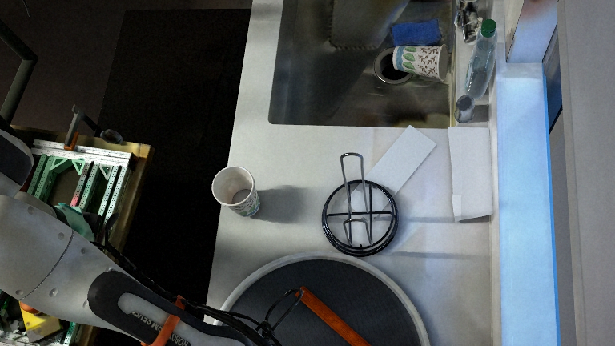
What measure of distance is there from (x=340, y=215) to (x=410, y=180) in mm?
176

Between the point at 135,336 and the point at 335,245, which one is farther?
the point at 335,245

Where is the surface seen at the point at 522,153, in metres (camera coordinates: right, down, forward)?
(0.427, -0.039, 1.202)

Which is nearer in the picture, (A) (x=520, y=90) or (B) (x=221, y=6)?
(A) (x=520, y=90)

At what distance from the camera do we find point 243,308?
124.8 cm

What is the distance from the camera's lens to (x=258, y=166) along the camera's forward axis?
1.387 metres

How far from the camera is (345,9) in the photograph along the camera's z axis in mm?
1745

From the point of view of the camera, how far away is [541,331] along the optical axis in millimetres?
1073

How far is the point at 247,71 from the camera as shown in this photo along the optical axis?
1487 millimetres

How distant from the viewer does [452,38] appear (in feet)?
5.427

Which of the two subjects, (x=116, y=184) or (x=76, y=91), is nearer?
(x=116, y=184)

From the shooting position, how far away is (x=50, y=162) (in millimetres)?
1513

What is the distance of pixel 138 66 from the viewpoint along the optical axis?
259.7 centimetres

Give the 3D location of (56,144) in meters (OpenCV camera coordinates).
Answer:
(-0.636, -0.072, 1.531)

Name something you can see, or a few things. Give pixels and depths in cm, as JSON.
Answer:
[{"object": "black wire holder", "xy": [331, 239], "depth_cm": 127.8}, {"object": "paper towel", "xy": [403, 162], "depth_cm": 133.7}, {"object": "paper cup", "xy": [427, 65], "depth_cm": 156.3}, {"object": "dish soap bottle", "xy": [483, 66], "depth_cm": 125.2}, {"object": "blue sponge", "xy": [419, 33], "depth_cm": 166.3}, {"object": "paper napkin", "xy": [474, 152], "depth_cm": 131.2}]

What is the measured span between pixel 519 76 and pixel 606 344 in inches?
26.12

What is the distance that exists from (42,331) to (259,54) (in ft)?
2.647

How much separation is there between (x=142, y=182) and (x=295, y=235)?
1.484ft
